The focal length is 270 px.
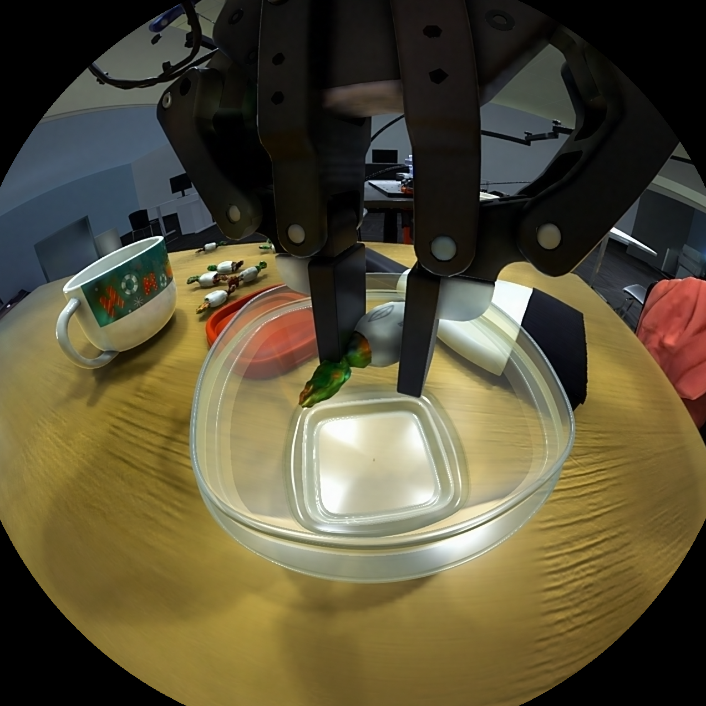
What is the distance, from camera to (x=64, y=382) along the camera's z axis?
6.67 inches

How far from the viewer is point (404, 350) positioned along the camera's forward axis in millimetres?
65

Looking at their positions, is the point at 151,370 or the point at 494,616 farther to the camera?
the point at 151,370

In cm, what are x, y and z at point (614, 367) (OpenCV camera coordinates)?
(25.6, 1.4, 17.4)

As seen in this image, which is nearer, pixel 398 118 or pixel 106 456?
pixel 106 456

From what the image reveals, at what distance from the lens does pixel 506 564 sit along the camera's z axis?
0.265 ft

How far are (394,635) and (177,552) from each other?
0.343 feet

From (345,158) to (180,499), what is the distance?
0.532 ft

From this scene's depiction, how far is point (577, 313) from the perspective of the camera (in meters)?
0.201

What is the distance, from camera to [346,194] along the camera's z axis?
66mm

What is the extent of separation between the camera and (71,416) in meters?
0.138

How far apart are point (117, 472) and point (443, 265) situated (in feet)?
0.657

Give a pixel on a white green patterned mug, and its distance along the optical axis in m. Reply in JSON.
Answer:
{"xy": [137, 308], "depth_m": 0.179}

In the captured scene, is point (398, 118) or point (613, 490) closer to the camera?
point (613, 490)

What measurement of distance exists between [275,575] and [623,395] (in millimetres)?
282

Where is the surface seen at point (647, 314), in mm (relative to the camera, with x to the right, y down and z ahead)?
(599, -79, 304)

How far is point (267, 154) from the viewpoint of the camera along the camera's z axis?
0.210 ft

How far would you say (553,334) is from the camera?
16.9cm
